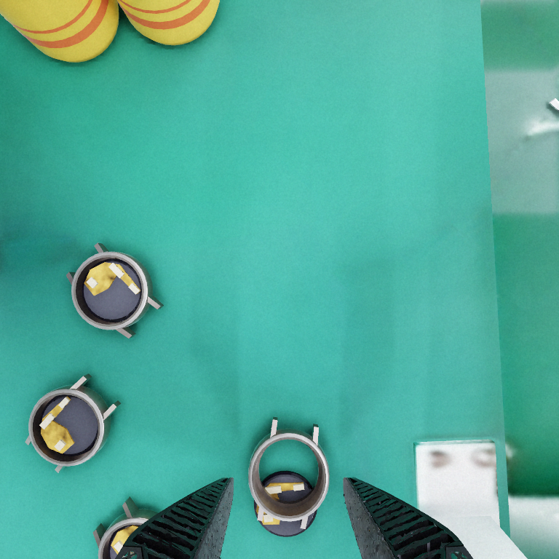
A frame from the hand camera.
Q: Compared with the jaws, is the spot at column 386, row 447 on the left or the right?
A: right
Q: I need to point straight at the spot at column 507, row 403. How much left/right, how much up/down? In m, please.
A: 0.127m right, then 0.037m up
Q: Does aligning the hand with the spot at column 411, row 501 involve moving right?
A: yes
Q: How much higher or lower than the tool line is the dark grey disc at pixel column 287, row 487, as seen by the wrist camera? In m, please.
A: 0.010m down
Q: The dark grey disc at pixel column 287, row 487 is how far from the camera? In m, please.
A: 0.142m
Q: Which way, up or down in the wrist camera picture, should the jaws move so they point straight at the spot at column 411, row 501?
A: down
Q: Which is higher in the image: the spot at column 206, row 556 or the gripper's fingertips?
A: the gripper's fingertips
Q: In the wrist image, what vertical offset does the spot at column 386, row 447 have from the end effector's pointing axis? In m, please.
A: 0.011m up
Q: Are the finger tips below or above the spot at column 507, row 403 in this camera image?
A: below
